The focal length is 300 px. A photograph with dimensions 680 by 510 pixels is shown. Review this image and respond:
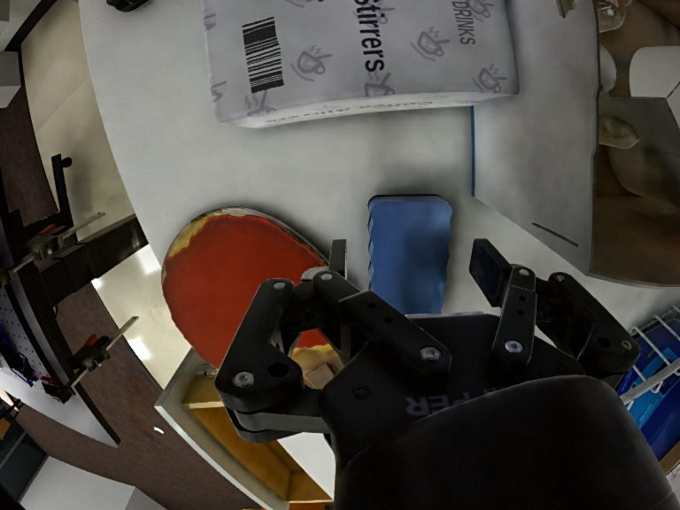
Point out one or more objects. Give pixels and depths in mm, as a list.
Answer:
- dish rack [638,391]: 151 mm

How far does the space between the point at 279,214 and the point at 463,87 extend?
0.141 m

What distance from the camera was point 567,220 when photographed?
0.090 m

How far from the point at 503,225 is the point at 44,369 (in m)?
0.643

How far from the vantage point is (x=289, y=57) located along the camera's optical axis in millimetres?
109

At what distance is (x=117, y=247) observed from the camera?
1.785 ft

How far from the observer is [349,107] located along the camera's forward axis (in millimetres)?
144

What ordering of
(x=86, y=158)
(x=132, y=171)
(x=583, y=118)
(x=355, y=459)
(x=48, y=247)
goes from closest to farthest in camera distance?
(x=355, y=459), (x=583, y=118), (x=132, y=171), (x=48, y=247), (x=86, y=158)

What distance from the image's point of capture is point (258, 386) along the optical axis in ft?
0.232

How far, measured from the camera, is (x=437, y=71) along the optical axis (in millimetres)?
109

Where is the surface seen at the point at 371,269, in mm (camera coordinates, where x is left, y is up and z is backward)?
(-21, -10, -204)

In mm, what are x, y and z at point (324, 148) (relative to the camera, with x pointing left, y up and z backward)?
(10, 68, -186)

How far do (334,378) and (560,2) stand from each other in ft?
0.496

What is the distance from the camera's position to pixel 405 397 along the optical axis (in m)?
0.069

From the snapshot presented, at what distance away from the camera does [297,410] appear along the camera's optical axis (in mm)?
74

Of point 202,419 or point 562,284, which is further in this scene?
point 202,419

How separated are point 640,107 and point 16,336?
76.1 centimetres

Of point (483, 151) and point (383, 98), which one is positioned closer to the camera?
point (383, 98)
